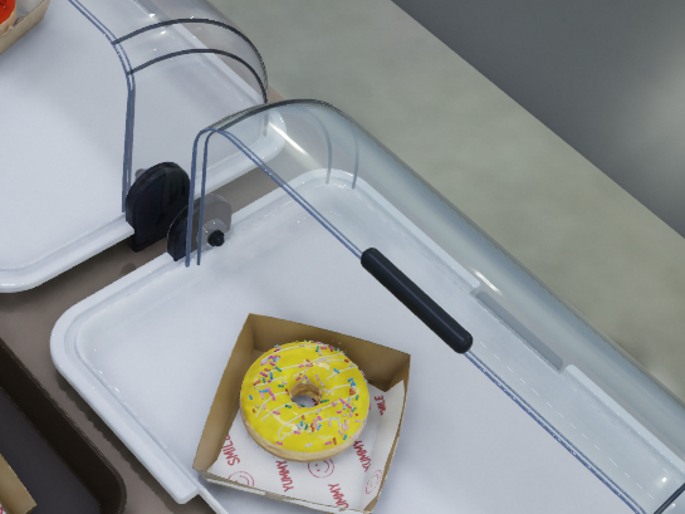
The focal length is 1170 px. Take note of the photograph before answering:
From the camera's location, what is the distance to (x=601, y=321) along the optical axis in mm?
2150

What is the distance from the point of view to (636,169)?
7.944 feet

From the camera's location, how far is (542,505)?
863 mm

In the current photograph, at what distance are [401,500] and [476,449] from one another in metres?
0.08

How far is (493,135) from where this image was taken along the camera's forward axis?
2427 mm

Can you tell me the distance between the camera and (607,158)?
2.43 meters

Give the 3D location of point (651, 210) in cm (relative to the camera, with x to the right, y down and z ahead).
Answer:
(62.9, -9.5, 235.1)

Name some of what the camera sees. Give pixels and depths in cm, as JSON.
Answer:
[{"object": "brown cardboard box", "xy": [395, 368], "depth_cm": 90.3}, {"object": "yellow donut", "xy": [294, 422], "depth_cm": 83.9}]

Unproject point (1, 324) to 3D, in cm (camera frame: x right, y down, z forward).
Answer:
(-26.0, 5.2, 91.3)

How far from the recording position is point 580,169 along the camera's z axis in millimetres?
2398

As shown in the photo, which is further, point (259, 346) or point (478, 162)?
point (478, 162)

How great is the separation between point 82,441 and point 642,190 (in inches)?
69.68

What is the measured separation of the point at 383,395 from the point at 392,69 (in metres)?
1.69

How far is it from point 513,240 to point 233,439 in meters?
1.46

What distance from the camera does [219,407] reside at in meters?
0.86

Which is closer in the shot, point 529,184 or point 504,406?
point 504,406

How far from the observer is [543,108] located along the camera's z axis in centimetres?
250.1

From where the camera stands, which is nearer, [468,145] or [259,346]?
[259,346]
